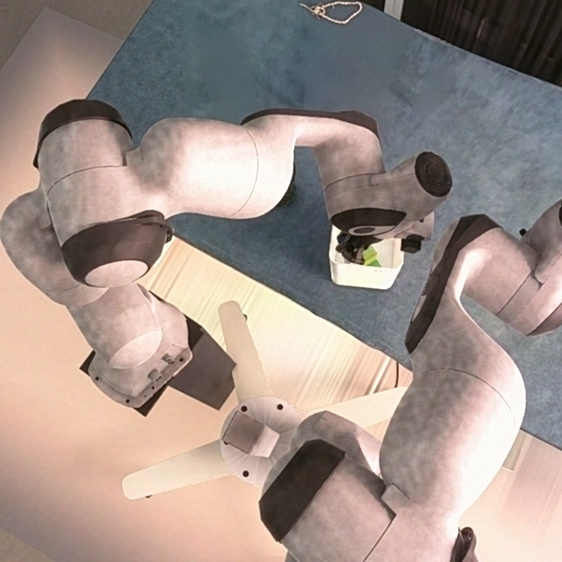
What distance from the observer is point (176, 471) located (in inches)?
71.42

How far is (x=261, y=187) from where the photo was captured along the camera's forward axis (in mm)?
760

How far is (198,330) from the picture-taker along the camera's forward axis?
1349 millimetres

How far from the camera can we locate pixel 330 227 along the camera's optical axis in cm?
140.1

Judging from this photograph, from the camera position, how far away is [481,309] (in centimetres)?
133.2

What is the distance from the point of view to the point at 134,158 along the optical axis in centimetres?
71.4

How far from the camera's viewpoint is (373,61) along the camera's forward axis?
4.925 ft

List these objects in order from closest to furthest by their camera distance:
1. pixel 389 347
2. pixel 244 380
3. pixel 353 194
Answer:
1. pixel 353 194
2. pixel 389 347
3. pixel 244 380

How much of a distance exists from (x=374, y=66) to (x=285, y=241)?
0.459 meters

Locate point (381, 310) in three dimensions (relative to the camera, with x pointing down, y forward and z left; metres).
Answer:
(0.060, 1.346, -0.205)

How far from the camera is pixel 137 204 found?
697 millimetres

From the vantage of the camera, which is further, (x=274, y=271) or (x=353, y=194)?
(x=274, y=271)

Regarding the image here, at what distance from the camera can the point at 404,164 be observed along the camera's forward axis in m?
0.944

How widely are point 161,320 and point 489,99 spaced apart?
0.863 m

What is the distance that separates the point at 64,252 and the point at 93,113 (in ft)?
0.516

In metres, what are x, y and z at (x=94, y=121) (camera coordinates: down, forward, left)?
(-0.174, 0.723, 0.204)

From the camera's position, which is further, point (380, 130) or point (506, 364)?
point (380, 130)

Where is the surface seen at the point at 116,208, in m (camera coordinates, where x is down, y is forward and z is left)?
(-0.075, 0.687, 0.171)

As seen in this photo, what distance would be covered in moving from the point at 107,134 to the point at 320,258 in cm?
72.5

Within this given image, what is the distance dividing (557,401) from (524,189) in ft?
1.453

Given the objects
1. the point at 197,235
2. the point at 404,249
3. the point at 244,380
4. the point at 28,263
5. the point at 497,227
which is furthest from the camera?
the point at 244,380

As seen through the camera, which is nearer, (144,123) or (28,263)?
(28,263)

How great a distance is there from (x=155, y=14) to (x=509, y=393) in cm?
131.5
